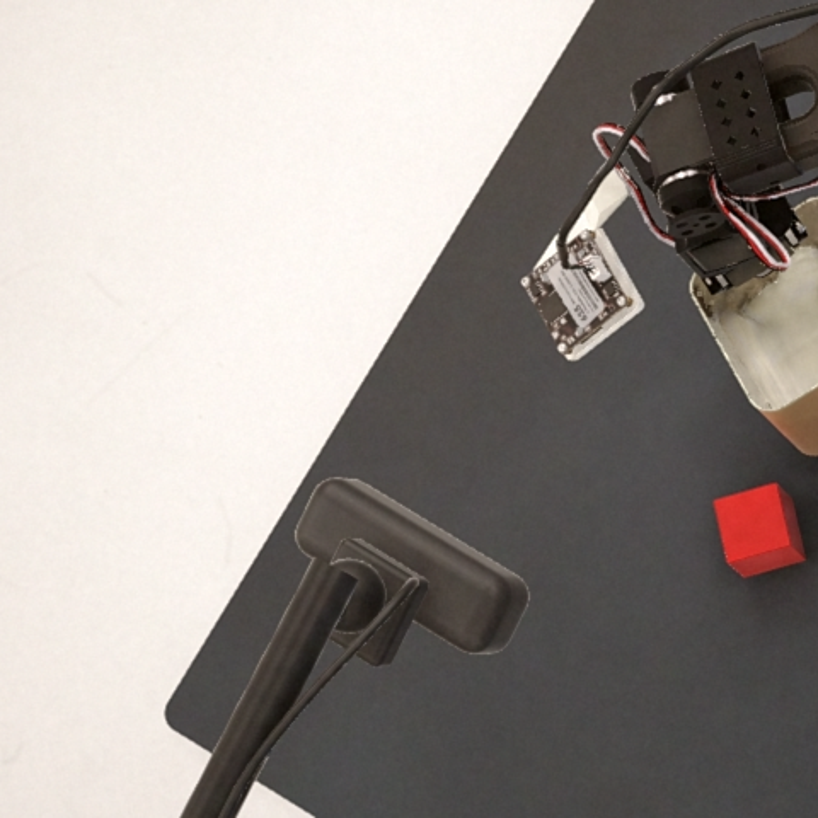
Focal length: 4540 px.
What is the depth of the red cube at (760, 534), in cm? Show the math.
Physical span ≈ 3.8 cm
Opposite edges: (748, 491), (770, 569)
Span in pixels = √((770 − 748)² + (569 − 491)²) = 81 px
Distance = focal length × physical span / span in pixels = 4540 × 3.8 / 81 = 213.0 cm
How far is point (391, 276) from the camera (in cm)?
212.2
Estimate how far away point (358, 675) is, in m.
2.073
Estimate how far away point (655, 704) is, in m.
2.032
